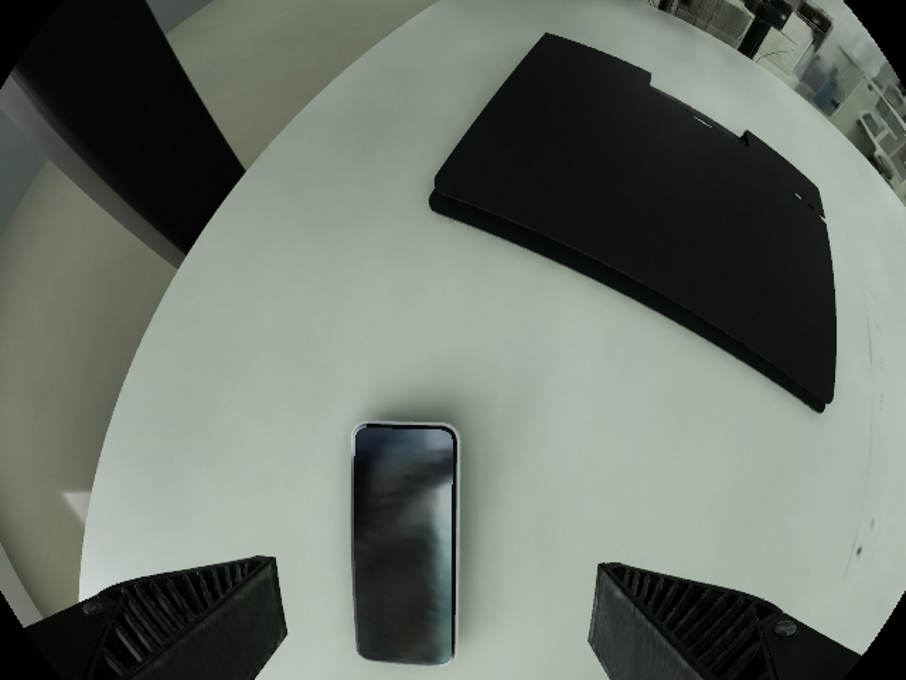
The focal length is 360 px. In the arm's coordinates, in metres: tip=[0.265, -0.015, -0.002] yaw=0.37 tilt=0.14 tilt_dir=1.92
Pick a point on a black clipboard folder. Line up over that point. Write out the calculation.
Black clipboard folder: at (637, 193)
Spot straight below the gripper: (455, 541)
Error right in the picture: about 0.114 m
Error up in the picture: about 0.185 m
Picture right, in the arm's axes = (cos(yaw), sin(yaw)) = (cos(0.37), sin(0.37)) = (0.932, 0.362)
Picture up, in the arm's axes = (-sin(yaw), cos(yaw)) = (-0.362, 0.932)
Move = error right * picture right + error up * picture up = 0.114 * (0.932, 0.362) + 0.185 * (-0.362, 0.932) = (0.039, 0.214) m
New position = tip + move = (0.265, -0.015) + (0.039, 0.214) = (0.304, 0.199) m
Distance to move = sqrt(0.039^2 + 0.214^2) = 0.218 m
Lined up to begin with (within 0.02 m)? 0.218 >= 0.02, so no
